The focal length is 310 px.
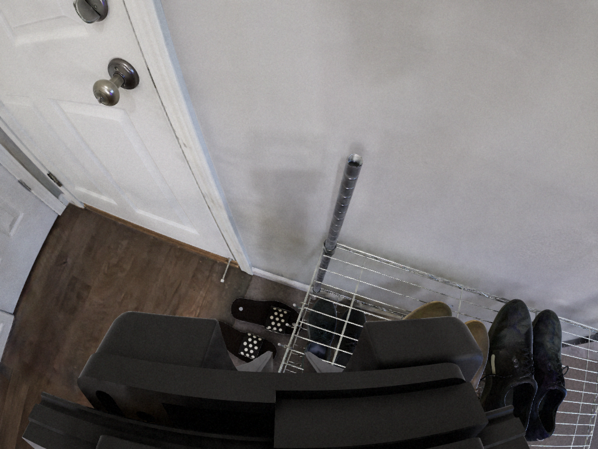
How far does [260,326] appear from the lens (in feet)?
3.75

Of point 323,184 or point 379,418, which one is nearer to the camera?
point 379,418

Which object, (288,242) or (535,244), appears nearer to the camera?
(535,244)

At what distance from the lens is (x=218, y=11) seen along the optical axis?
280mm

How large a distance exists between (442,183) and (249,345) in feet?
2.95

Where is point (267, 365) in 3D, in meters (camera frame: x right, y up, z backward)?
(-0.013, -0.059, -0.120)

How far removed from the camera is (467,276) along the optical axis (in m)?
0.66

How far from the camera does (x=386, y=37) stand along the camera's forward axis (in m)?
0.26

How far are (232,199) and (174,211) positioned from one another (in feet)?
1.11

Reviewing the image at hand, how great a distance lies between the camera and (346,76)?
320 millimetres

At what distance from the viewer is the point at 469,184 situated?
0.40m

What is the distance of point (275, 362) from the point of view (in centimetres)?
108.3

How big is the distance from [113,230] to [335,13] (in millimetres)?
1426

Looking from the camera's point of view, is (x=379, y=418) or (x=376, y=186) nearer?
(x=379, y=418)

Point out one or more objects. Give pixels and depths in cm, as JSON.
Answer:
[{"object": "wire shoe rack", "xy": [353, 162], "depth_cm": 40.9}]

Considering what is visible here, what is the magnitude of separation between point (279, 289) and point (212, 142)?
799 millimetres

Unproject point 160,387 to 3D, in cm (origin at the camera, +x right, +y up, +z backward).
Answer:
(-1.8, -2.2, -3.4)

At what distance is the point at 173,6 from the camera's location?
0.28m
